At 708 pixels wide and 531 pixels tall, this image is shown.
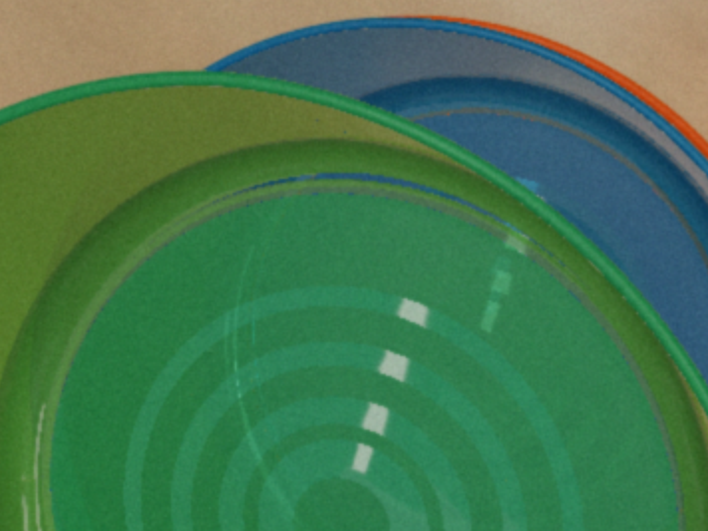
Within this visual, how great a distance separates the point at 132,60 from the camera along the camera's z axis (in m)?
0.294

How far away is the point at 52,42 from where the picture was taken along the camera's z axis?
299mm

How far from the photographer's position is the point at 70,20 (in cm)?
29.7

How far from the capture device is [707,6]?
0.852ft

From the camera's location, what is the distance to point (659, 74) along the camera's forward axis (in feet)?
0.867

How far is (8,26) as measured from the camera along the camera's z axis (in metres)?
0.301
